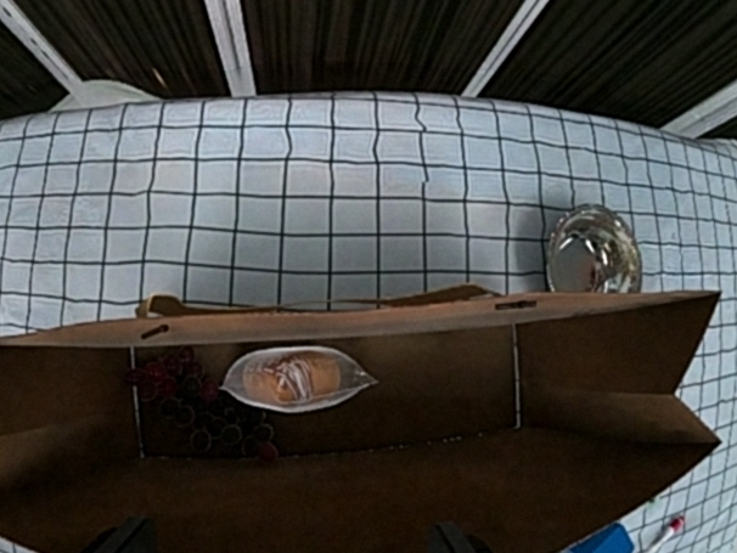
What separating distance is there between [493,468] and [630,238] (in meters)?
0.306

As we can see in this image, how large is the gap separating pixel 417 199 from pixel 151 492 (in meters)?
0.360

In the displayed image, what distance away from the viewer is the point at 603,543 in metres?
0.377

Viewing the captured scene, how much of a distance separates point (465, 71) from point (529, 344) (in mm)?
646

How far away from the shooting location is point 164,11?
0.530m

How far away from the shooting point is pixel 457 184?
0.452 metres

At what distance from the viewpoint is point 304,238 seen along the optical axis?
1.385 feet

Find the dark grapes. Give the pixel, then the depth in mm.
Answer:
(208,415), 365 mm

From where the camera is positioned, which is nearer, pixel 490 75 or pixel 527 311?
pixel 527 311

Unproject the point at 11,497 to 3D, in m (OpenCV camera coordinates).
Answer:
(-0.201, 0.135, 0.166)

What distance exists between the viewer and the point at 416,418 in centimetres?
41.7

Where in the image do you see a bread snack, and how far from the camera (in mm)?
[270, 387], 312 mm

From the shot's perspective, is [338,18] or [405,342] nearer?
[405,342]

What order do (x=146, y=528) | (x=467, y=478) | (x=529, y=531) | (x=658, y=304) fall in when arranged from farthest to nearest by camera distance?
(x=467, y=478) → (x=658, y=304) → (x=529, y=531) → (x=146, y=528)

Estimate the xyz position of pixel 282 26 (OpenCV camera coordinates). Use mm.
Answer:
(-141, -440, 660)

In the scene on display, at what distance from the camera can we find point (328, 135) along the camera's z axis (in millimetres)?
437

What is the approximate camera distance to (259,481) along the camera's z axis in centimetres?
28.1

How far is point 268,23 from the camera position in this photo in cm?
64.6

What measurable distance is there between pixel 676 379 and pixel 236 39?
76.1cm
